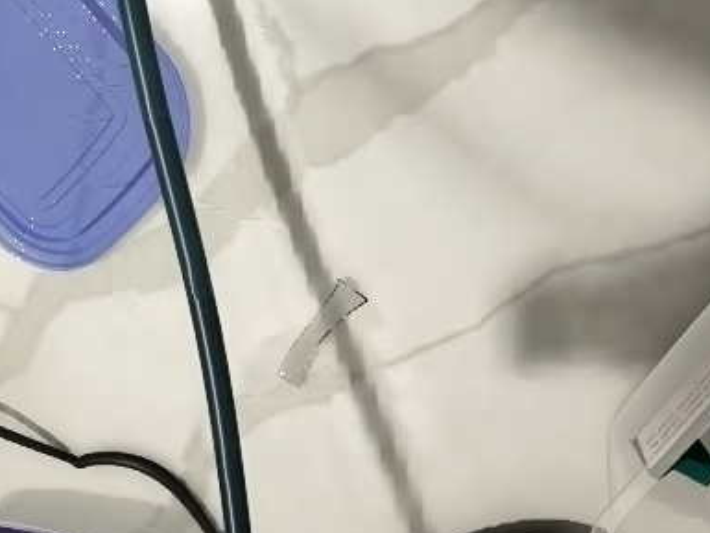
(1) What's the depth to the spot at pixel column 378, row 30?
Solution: 22.3cm.
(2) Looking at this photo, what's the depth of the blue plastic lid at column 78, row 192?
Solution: 25.5cm.
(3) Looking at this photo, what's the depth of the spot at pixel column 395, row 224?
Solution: 25.5cm.
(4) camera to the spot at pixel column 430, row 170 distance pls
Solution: 24.4cm.
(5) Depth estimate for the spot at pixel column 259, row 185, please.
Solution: 25.3cm.
